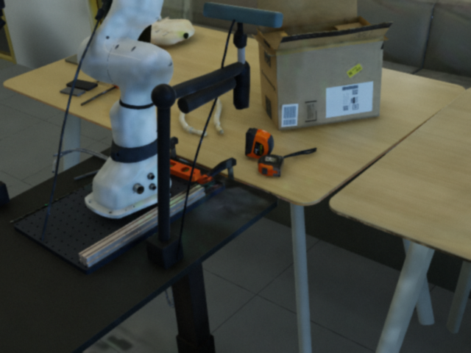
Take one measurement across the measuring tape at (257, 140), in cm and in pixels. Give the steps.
Real size ≈ 8.1 cm
Edge pixels: (245, 142), (273, 144)
Size in pixels = √((273 - 245)² + (144 - 142)²) = 28 px
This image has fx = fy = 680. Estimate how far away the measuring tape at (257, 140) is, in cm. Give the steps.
Distance = focal length × real size / size in pixels = 680 × 8.1 / 28 = 196.7 cm
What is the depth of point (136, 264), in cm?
151.2
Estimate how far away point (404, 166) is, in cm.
185.4
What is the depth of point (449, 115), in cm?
210.5
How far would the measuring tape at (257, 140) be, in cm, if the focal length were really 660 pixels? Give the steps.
Distance = focal length × real size / size in pixels = 660 × 8.1 / 28 = 190.9 cm
